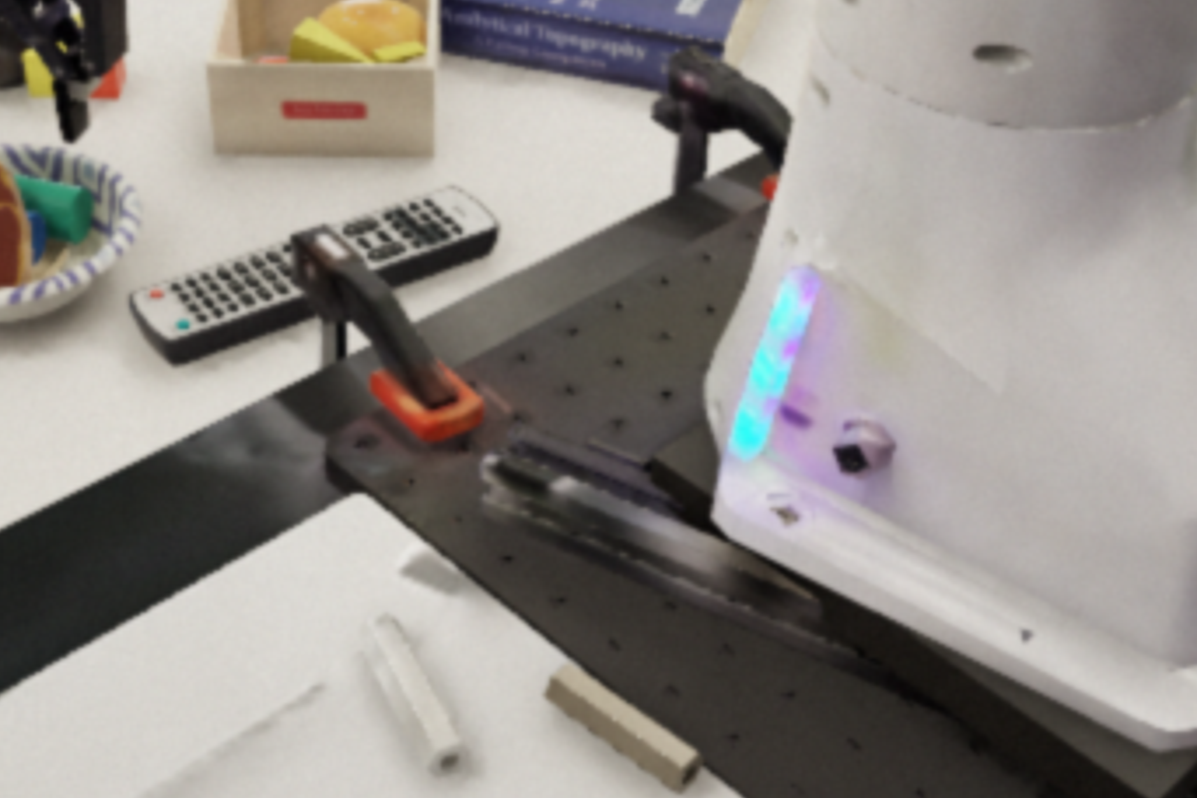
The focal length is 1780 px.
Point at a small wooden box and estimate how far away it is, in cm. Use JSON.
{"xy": [404, 120], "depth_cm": 105.3}
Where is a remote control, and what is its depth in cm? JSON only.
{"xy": [183, 302], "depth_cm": 91.7}
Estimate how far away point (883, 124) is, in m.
0.484
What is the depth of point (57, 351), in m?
0.916
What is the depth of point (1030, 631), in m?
0.511
